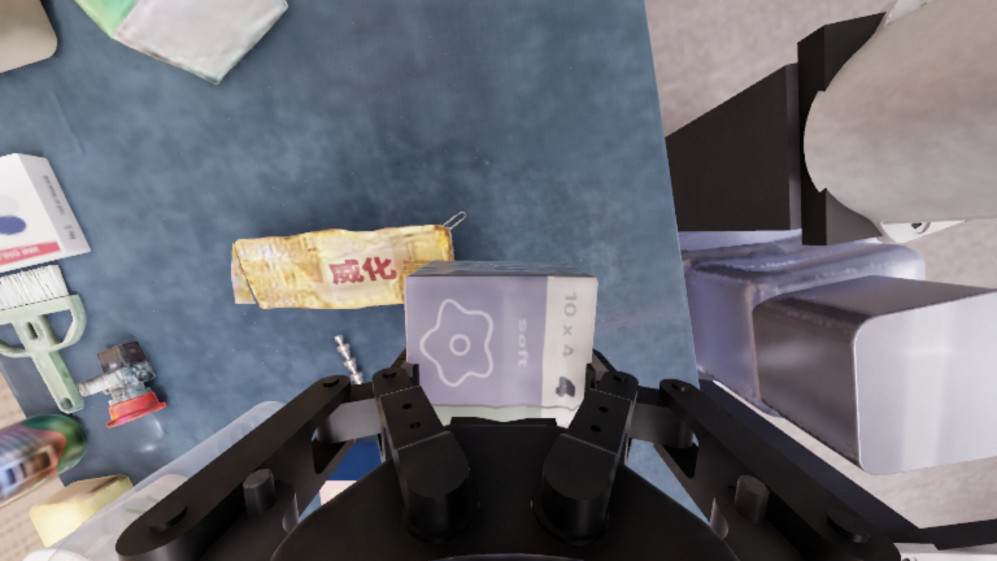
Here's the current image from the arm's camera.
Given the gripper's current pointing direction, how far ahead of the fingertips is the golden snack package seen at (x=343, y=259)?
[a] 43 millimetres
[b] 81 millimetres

b

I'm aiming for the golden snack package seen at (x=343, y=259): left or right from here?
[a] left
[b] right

a

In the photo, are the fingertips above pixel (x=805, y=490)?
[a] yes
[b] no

a

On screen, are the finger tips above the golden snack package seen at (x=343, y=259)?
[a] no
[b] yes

a

